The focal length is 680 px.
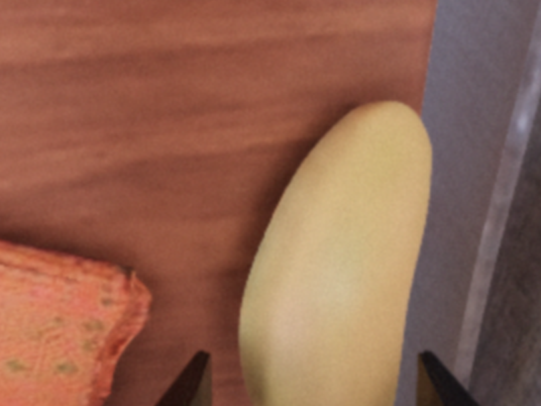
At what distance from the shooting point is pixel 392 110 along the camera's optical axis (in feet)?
0.38

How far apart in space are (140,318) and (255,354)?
27 millimetres

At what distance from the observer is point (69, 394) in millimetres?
145

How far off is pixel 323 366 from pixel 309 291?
0.049 ft

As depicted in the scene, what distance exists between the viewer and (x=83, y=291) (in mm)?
129

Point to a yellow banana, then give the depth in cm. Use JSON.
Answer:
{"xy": [332, 332], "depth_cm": 12.0}

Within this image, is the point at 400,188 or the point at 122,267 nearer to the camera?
the point at 400,188

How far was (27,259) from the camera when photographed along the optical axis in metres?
0.13

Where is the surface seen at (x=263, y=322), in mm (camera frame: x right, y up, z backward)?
(-1, -22, -126)

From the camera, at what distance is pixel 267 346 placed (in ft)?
0.42

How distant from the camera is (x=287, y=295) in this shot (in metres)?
0.12

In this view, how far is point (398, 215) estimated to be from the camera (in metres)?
0.11

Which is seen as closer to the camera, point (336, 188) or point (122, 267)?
point (336, 188)

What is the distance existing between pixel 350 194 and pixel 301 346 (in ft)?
0.10

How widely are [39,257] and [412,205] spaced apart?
6.8 centimetres

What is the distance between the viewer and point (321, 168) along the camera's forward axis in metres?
0.12

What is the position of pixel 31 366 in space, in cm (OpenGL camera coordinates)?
(-4.7, -3.2, -13.7)
